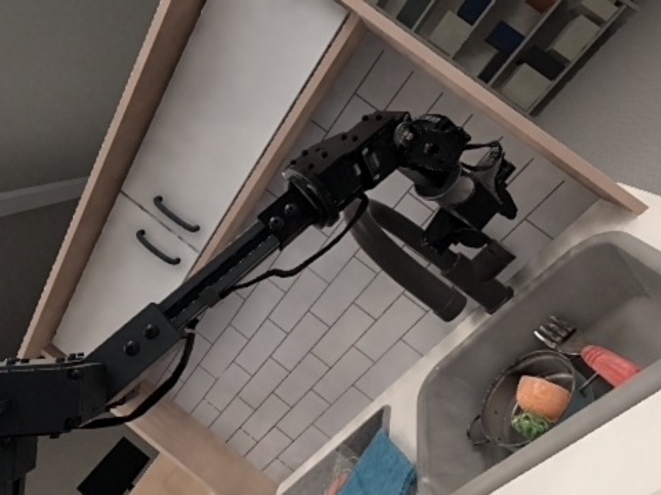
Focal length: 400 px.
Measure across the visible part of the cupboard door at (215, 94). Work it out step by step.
True size ≈ 12.8 cm
Endpoints: (175, 69), (277, 133)
Size in pixels = sqrt((277 - 175)^2 + (133 - 69)^2) = 120 px
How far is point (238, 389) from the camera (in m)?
0.604
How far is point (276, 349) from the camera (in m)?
0.560
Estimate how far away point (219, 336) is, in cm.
58.3
